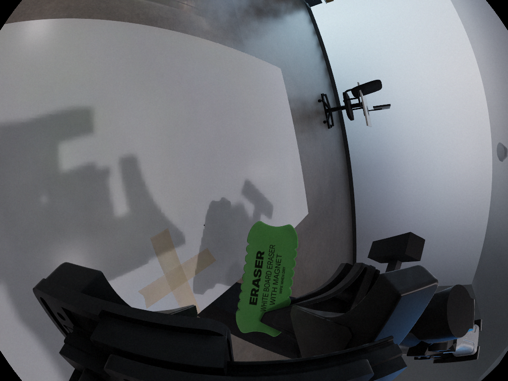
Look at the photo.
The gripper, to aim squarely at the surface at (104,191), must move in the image up.
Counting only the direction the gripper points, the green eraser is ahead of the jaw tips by 0.07 m.
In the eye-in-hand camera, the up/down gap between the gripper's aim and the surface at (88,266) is 0.02 m up.
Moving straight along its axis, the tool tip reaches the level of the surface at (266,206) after 0.25 m.
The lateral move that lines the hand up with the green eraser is 0.03 m right.
